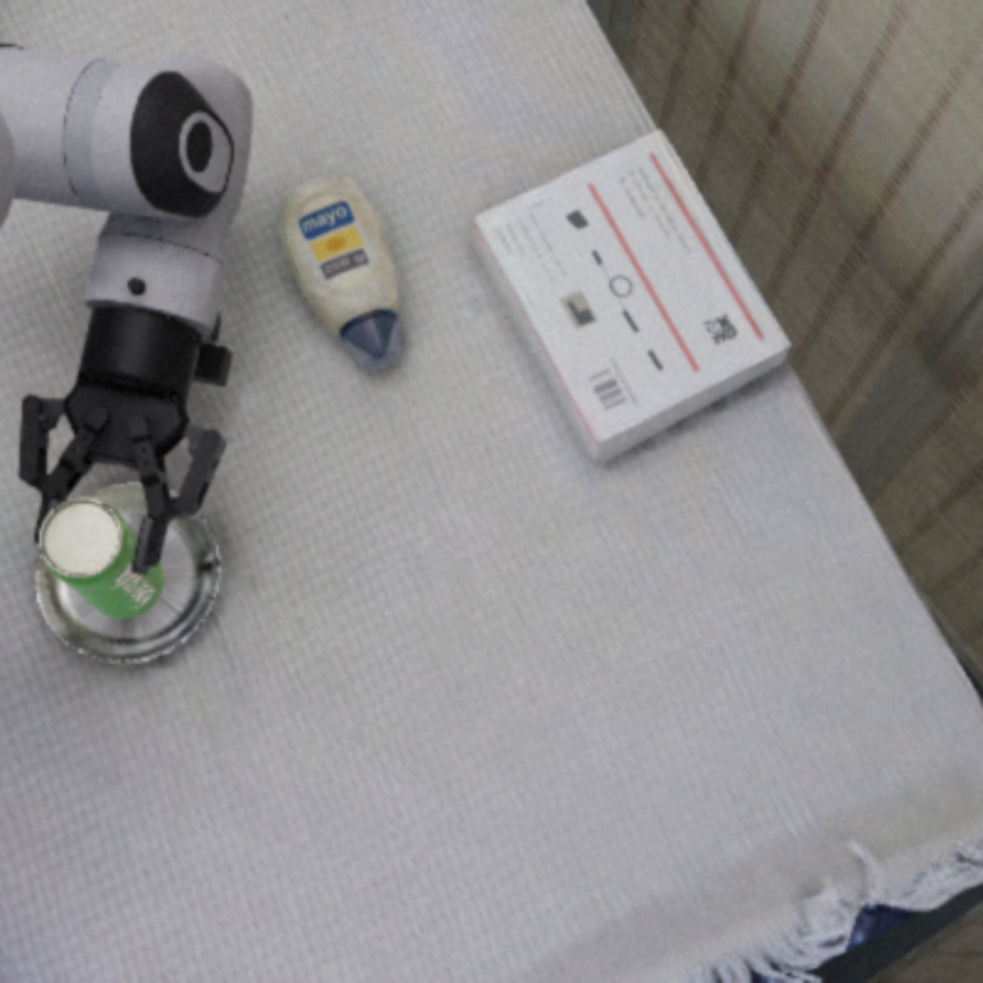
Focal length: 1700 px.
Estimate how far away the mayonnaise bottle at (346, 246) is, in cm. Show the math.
Actual size ≈ 7.7 cm
Edges: (290, 269), (385, 232)
Size in the image = √((385 - 290)² + (269 - 232)²) = 102 px
Distance from the camera = focal length · actual size / size in the image = 1700 · 7.7 / 102 = 128.3 cm
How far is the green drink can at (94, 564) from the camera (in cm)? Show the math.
Actual size ≈ 5.4 cm
Edges: (71, 588), (131, 528)
Size in the image = √((131 - 71)² + (588 - 528)²) = 85 px
Distance from the camera = focal length · actual size / size in the image = 1700 · 5.4 / 85 = 108.0 cm
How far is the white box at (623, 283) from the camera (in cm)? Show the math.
Actual size ≈ 20.8 cm
Edges: (561, 174), (695, 409)
Size in the image = √((695 - 561)² + (409 - 174)²) = 271 px
Distance from the camera = focal length · actual size / size in the image = 1700 · 20.8 / 271 = 130.5 cm
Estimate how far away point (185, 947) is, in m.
1.189
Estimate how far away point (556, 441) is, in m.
1.285
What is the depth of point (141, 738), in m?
1.224
